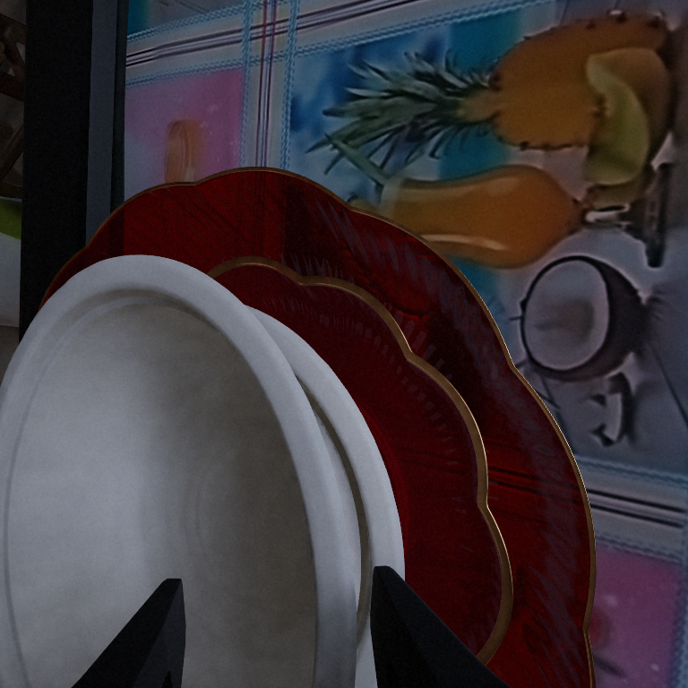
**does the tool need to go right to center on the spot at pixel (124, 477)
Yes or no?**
No

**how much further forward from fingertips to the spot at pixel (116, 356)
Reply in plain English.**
Something like 9.4 cm.

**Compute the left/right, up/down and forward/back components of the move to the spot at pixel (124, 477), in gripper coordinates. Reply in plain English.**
Using the gripper's own axes, the move from the fingertips to the spot at pixel (124, 477) is 5.6 cm left, 4.1 cm down and 10.0 cm forward.

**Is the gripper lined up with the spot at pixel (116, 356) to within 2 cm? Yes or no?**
No

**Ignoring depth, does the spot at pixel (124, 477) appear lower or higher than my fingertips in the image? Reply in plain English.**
In the image, the spot at pixel (124, 477) appears higher than the fingertips.

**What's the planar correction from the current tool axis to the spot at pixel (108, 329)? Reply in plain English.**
Needs 5.1 cm left and 2.3 cm up to point at the spot at pixel (108, 329).

